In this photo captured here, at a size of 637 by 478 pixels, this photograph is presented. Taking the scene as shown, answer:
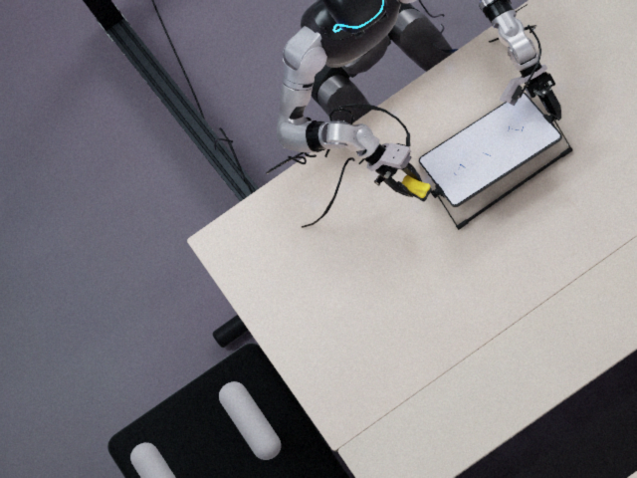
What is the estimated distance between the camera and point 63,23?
561.7cm

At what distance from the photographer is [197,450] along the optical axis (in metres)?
4.869

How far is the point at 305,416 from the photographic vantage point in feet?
15.972

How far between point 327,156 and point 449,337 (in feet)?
1.645

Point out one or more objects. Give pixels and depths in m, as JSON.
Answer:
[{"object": "whiteboard", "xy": [452, 162], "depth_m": 4.557}]

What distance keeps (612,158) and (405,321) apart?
59.1 cm

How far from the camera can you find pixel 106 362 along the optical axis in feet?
17.756

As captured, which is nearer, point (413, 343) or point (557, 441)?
point (413, 343)

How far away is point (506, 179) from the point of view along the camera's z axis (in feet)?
15.042

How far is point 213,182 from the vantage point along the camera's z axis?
547.4 centimetres

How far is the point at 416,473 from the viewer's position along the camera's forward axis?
14.695 feet

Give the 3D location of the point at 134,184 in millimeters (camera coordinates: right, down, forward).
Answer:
(-497, -147, 5500)

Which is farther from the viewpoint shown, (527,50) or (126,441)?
(126,441)

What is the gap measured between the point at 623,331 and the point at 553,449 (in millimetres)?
813

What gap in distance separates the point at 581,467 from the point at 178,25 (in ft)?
5.314

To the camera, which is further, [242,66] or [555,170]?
[242,66]

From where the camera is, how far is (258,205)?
4644 mm

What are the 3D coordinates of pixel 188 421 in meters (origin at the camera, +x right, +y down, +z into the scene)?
(-0.312, 0.439, 4.885)
